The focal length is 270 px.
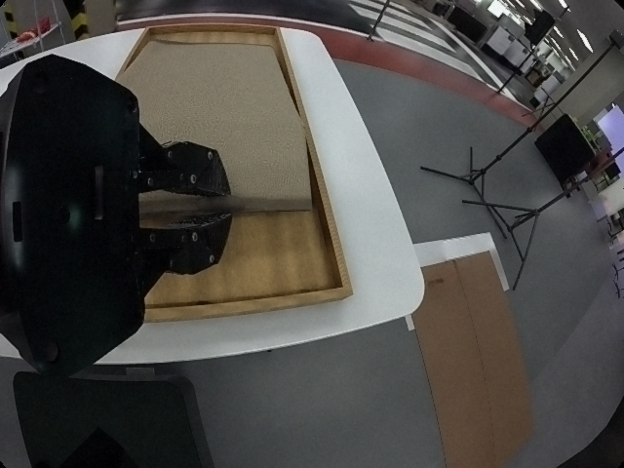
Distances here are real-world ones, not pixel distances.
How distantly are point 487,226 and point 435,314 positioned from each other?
869 mm

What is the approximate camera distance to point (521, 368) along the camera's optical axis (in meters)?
1.174

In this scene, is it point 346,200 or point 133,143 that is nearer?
point 133,143

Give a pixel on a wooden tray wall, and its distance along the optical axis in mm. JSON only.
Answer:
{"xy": [324, 212], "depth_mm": 253}

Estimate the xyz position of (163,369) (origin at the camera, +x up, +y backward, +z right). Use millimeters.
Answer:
(-489, -771, -538)

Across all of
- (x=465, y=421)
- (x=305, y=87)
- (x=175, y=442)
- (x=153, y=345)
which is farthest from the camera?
(x=465, y=421)

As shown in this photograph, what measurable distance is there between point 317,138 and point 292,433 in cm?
98.7

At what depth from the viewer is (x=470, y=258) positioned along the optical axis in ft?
4.569

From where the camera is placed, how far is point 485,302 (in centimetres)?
129.1

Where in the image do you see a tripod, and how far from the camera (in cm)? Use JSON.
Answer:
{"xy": [478, 172], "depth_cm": 159.6}

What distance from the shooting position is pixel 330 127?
0.342 m

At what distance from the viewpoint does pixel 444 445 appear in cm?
88.0

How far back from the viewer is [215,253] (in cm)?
16.1

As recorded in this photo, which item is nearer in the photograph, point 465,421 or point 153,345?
point 153,345

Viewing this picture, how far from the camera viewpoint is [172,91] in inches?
8.62

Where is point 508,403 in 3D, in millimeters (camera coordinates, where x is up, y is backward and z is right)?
(-1011, -1049, 1174)

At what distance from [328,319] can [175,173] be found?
0.180 metres

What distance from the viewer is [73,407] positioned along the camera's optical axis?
389 mm

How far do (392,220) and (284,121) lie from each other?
16.7 centimetres
